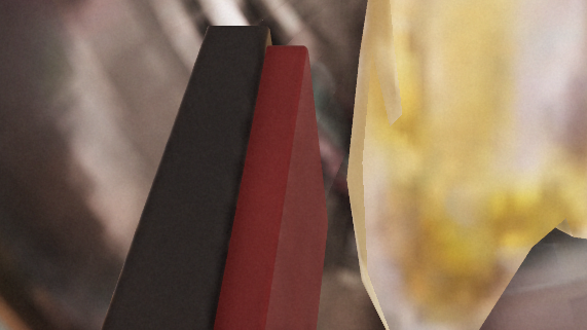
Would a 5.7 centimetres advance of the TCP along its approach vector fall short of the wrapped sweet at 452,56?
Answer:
no
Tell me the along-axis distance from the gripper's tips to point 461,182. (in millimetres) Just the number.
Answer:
27
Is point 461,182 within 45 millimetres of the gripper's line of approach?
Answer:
yes
